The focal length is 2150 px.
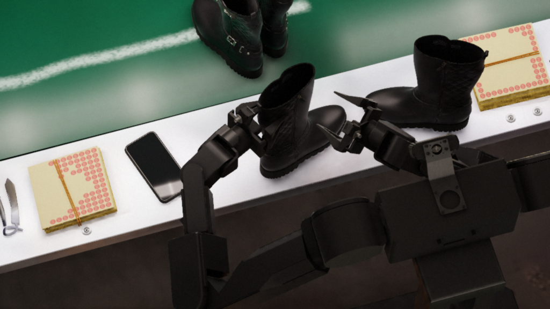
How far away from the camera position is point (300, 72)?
14.737 feet

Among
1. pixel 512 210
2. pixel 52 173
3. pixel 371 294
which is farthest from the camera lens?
pixel 371 294

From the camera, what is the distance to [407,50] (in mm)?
4873

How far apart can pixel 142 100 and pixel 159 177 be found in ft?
0.686

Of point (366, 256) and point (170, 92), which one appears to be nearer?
point (366, 256)

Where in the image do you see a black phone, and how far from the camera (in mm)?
(156, 168), 4705 mm

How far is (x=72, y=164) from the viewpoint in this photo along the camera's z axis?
4.691m

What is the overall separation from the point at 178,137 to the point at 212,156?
35.6 cm

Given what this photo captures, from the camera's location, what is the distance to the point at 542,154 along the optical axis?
416.1cm

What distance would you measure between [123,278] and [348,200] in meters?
1.416

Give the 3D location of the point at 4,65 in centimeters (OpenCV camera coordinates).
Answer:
(-60.8, -20.1, 484.0)

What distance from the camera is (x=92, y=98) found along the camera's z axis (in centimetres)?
480.9

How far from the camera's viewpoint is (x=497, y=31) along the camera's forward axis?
15.874 feet

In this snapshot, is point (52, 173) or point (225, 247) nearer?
point (225, 247)

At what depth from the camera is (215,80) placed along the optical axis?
483.3 cm

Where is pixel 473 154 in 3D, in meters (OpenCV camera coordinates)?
(0.414, 0.001, 4.479)

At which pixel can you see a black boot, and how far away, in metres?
(233,18), 4.620 metres

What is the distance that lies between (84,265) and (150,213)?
80.6cm

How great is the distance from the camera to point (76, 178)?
4.677m
